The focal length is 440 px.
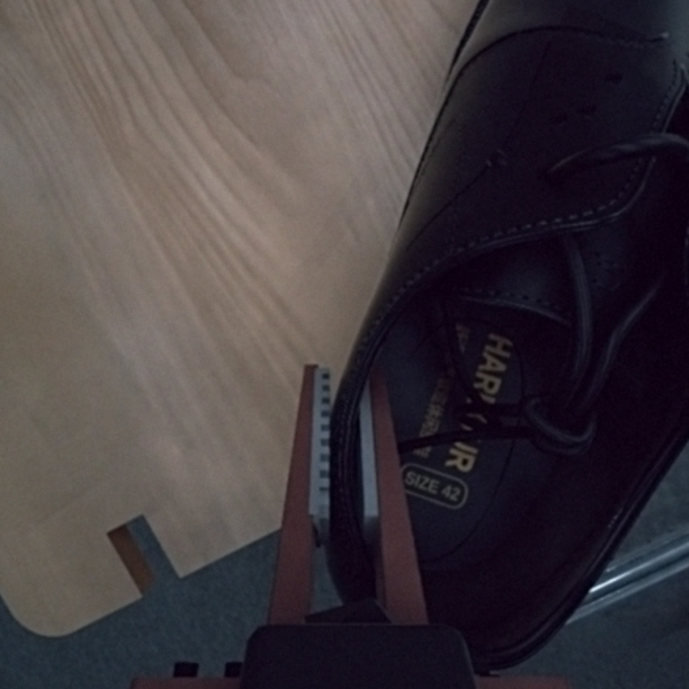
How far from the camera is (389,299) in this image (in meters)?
0.099

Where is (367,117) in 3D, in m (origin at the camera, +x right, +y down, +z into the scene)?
(0.010, -0.106, 0.201)

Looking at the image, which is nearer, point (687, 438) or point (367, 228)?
point (687, 438)

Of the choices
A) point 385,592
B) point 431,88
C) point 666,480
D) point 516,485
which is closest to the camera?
point 385,592

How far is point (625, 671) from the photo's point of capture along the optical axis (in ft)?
3.318

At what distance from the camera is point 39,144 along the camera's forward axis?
206 mm

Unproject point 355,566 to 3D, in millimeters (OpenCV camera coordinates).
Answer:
(2, 50, 101)

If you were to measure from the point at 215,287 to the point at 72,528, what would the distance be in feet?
0.482

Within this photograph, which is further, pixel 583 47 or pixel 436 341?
pixel 436 341

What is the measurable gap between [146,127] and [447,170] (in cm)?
17.0

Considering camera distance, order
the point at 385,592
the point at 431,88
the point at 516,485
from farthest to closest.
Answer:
the point at 431,88, the point at 516,485, the point at 385,592

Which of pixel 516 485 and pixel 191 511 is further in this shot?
pixel 191 511

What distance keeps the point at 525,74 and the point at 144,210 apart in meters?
0.177

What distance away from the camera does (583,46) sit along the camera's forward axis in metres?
0.095

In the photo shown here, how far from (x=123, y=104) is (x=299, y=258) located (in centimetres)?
11.2

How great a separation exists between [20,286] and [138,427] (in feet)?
0.302

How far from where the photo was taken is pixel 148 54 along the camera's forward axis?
0.200 m

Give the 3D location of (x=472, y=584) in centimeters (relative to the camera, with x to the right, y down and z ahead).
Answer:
(4.0, 7.6, 14.1)

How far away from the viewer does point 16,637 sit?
1.048 m

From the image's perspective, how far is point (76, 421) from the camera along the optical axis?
0.221 metres

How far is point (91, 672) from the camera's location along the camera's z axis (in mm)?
1052

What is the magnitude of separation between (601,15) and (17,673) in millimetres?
1543

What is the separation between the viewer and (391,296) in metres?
0.099
